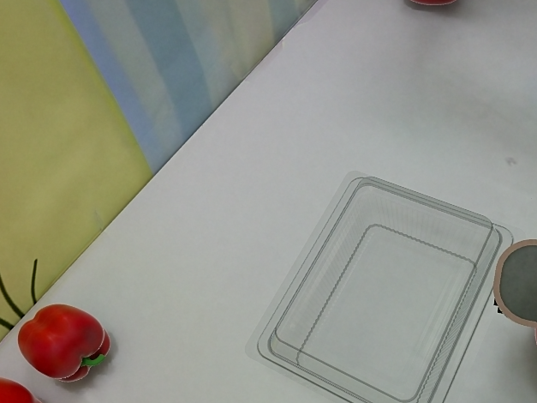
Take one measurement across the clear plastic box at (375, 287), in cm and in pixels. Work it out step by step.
Physical size: about 18.6 cm
Edges: (302, 249), (481, 344)
Size in pixels = sqrt((481 - 302)^2 + (344 - 249)^2) = 203 px
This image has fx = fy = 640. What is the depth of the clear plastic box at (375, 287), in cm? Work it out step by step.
Distance = focal length * physical size / size in pixels = 640 * 18.6 / 203 = 58.6 cm
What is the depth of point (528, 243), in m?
0.394
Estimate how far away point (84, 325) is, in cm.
62.7
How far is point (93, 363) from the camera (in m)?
0.637
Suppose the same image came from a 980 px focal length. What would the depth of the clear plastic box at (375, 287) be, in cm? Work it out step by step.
Distance = focal length * physical size / size in pixels = 980 * 18.6 / 203 = 89.8 cm
